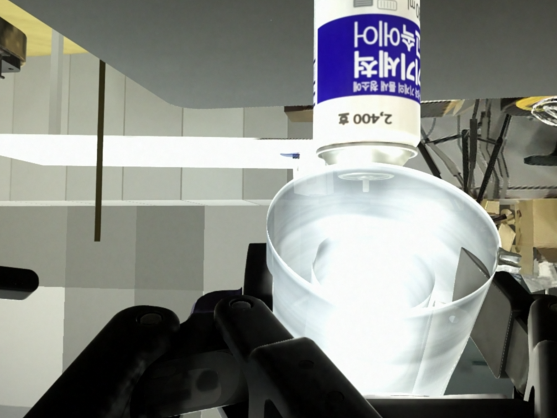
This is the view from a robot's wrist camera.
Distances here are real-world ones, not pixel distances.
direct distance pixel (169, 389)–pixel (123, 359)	1.8 centimetres
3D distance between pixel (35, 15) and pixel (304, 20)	26.3 centimetres
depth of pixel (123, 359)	9.8 centimetres
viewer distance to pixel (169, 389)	11.1 centimetres
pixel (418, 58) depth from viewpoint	29.7 centimetres
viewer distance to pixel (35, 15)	52.7 centimetres
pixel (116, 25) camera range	55.0 centimetres
